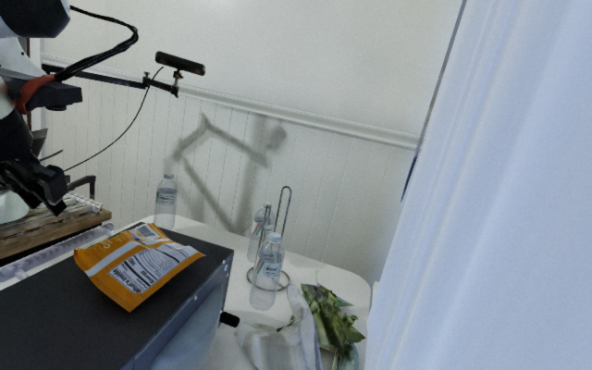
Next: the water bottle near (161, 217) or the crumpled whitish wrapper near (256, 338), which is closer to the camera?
Between the water bottle near (161, 217) and the crumpled whitish wrapper near (256, 338), the one closer to the camera is the crumpled whitish wrapper.

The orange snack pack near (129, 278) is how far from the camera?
The orange snack pack near (129, 278) is at a depth of 43 cm.

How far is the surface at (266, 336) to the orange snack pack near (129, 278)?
Going straight from the surface at (266, 336) to the orange snack pack near (129, 278) covers 32 cm.

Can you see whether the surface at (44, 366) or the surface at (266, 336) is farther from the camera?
Looking at the surface at (44, 366) and the surface at (266, 336), the one further back is the surface at (266, 336).

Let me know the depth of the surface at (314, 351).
Along the camera's viewing axis, the surface at (314, 351) is 55 cm out.

